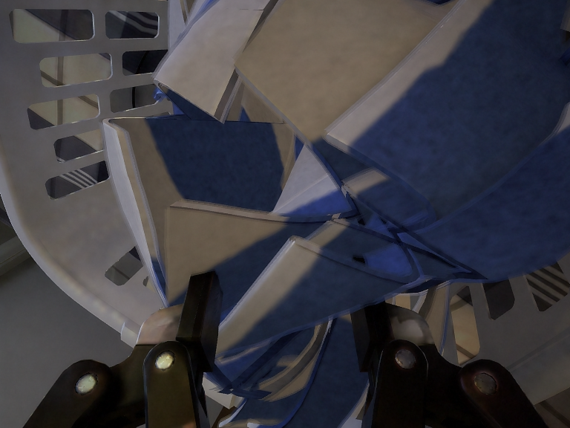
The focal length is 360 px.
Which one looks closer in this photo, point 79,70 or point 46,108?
point 79,70

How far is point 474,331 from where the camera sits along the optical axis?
469 mm

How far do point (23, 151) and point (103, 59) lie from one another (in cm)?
24.7

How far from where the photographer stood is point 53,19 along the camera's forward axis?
0.472m

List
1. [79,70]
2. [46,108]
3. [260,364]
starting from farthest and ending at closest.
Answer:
[46,108] → [79,70] → [260,364]

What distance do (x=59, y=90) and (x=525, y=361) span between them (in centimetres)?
37.2

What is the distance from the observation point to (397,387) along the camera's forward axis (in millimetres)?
88

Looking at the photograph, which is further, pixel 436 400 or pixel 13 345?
pixel 13 345

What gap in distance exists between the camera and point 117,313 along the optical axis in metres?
0.333

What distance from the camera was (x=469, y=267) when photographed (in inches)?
4.16

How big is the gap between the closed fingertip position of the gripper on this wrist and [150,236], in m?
0.054

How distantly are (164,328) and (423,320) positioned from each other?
0.248ft

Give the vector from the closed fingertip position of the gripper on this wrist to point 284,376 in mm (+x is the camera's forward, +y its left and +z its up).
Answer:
(21, 0, -55)

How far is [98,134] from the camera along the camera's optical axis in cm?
56.2

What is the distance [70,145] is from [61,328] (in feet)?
2.933

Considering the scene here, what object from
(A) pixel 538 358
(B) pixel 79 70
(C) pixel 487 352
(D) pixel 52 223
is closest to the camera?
(A) pixel 538 358

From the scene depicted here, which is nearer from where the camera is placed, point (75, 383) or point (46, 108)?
point (75, 383)

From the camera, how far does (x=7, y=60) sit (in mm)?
255

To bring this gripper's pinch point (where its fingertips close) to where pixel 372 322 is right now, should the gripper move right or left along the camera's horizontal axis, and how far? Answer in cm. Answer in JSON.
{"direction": "right", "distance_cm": 2.5}

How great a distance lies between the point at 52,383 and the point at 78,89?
1.152 metres

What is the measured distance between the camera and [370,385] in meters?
0.106

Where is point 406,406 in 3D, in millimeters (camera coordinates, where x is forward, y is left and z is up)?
(84, -28, -45)

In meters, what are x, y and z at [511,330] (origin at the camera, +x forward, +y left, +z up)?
(0.208, -0.130, -0.067)

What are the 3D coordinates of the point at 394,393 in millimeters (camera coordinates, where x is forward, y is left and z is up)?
(86, -26, -43)

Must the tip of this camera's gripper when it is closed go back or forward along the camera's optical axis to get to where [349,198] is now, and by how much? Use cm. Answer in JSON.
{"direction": "back", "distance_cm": 1.8}

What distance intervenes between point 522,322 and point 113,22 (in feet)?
1.709

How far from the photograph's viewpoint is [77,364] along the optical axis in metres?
0.092
